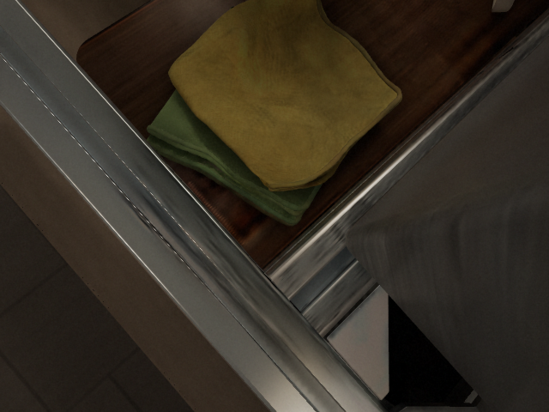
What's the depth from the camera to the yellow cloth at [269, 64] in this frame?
20.8 cm
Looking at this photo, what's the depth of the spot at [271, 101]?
20.3 cm
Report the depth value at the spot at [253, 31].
20.0 cm
